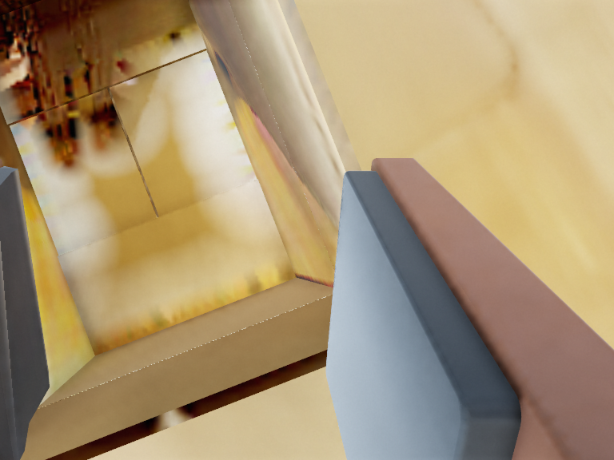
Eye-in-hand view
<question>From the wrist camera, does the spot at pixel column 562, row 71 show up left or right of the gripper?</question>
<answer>right</answer>
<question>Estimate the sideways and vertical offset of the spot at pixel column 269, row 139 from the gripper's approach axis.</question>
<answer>1.8 centimeters right and 1.8 centimeters down</answer>
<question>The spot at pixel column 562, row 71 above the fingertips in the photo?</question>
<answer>yes</answer>
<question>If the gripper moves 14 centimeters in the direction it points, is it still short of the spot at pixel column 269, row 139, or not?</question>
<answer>no</answer>
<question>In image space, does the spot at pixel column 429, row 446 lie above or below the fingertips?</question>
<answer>below</answer>
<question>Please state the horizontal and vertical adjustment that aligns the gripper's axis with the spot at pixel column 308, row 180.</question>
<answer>2.3 centimeters right and 1.7 centimeters down</answer>
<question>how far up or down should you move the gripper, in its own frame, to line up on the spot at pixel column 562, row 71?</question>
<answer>1.7 centimeters down</answer>
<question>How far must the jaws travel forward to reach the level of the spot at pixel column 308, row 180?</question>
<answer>about 7.2 centimeters</answer>
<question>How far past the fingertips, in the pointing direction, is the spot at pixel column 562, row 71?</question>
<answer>about 17.9 centimeters</answer>
